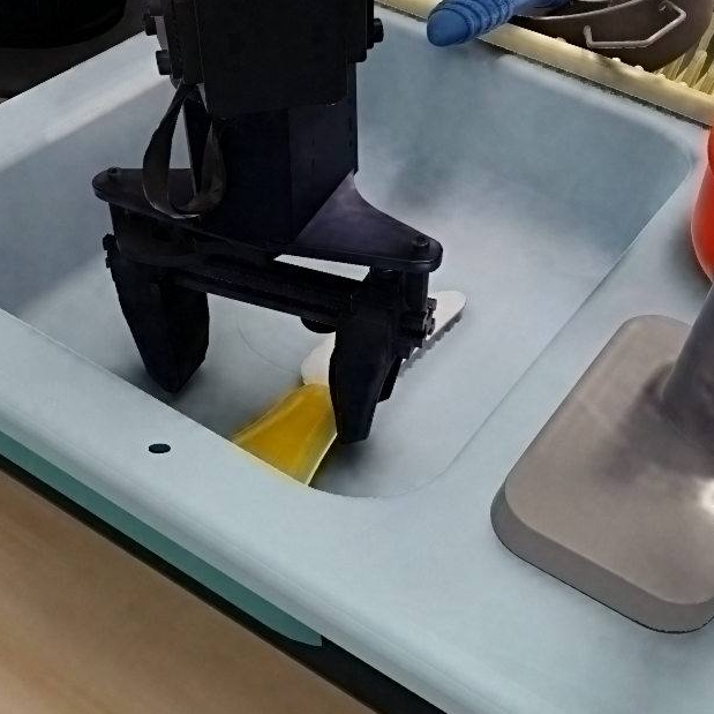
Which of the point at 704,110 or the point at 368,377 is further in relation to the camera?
the point at 704,110

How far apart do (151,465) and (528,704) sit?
3.80 inches

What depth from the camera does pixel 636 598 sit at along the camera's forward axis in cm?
20.3

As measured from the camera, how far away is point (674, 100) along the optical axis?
0.361 metres

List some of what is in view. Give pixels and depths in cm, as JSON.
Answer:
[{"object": "blue handled fork", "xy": [473, 19], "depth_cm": 35.9}]

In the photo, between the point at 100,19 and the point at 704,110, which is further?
the point at 100,19

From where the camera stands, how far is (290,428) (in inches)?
11.58

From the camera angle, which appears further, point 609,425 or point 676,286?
point 676,286

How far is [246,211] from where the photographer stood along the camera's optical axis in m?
0.261

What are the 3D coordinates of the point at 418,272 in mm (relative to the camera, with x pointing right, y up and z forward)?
(15, 21, 259)

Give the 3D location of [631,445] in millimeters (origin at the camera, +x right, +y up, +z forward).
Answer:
(63, -20, 230)

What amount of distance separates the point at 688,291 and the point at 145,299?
15.5cm

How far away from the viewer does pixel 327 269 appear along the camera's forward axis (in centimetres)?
37.3

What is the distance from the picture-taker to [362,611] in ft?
0.663

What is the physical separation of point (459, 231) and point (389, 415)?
0.348ft

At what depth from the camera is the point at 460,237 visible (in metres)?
0.395

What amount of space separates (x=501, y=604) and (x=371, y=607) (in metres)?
0.027

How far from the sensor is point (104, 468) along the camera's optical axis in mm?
226
